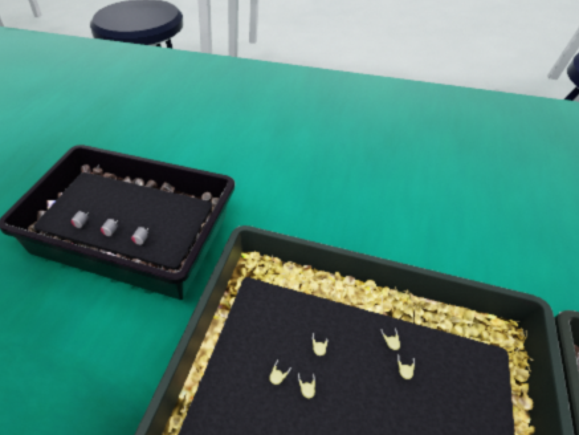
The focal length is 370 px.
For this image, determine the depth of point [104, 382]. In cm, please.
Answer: I'd say 18.6 cm.
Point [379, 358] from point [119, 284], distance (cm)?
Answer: approx 17.0 cm
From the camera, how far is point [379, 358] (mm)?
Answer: 200 mm from the camera.
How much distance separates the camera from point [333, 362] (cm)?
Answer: 19.5 cm, roughly.
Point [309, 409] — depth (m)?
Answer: It's about 0.175 m away.
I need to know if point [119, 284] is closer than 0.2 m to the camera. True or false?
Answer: False
